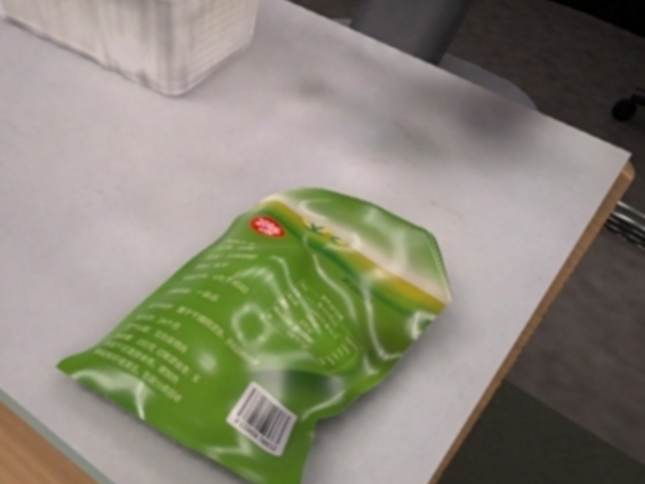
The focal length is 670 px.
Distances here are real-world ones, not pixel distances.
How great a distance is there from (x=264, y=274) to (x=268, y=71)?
11.58 inches

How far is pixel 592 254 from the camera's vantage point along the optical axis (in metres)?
1.50

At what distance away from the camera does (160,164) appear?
0.51 m

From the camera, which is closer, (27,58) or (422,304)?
(422,304)

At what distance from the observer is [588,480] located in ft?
3.66

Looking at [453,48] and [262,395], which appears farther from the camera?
[453,48]

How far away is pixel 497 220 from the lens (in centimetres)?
52.5

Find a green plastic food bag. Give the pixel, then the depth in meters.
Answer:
[244, 365], 0.359 meters

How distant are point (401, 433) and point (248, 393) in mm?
94

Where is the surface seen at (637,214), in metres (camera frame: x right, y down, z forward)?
(0.684, -0.057, 1.541)

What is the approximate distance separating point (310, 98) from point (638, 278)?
1.11 m

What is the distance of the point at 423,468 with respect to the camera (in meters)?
0.37

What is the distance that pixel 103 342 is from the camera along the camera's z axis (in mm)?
370

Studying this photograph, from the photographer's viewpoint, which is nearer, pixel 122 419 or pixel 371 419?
pixel 122 419

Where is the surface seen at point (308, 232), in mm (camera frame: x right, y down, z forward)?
(-10, -6, 446)

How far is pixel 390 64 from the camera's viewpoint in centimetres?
66.4

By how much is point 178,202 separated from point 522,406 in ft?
2.95

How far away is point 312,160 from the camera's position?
1.781 feet
